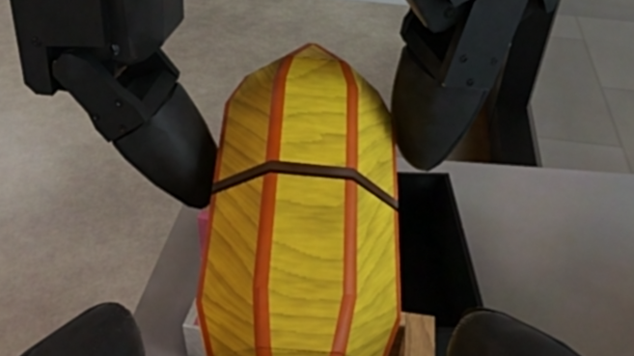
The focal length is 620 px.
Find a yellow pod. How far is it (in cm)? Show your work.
Location: (332, 255)
Endpoints: (199, 328), (390, 346)
Apparent span = √((390 − 199)² + (346 − 328)²) = 192 px
True span ≈ 4.2 cm
Distance = focal length × true span / apparent span = 620 × 4.2 / 192 = 13.6 cm
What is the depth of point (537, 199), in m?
0.483
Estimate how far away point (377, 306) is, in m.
0.135
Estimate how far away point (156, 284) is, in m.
0.410
